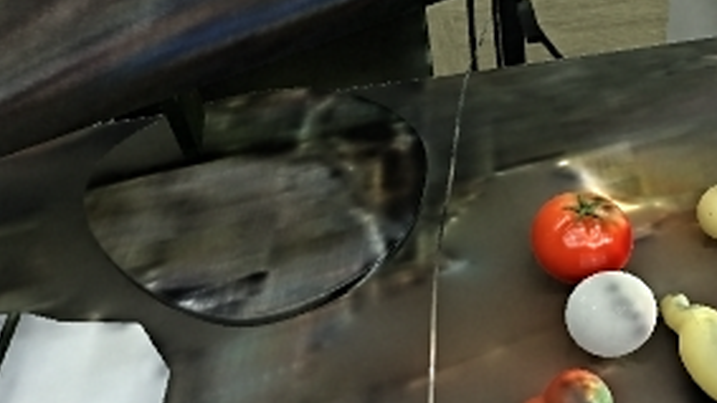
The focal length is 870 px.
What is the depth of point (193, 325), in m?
0.52
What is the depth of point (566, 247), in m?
0.49
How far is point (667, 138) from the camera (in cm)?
62.2
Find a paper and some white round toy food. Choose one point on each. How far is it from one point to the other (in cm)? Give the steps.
Paper: pixel (72, 401), depth ≈ 47.7 cm
White round toy food: pixel (627, 323), depth ≈ 44.9 cm
Difference in the image plane ≈ 30.5 cm
Depth difference = 47.7 − 44.9 = 2.8 cm
Distance = √(difference in the image plane² + depth difference²) = √(30.5² + 2.8²) = 30.6 cm
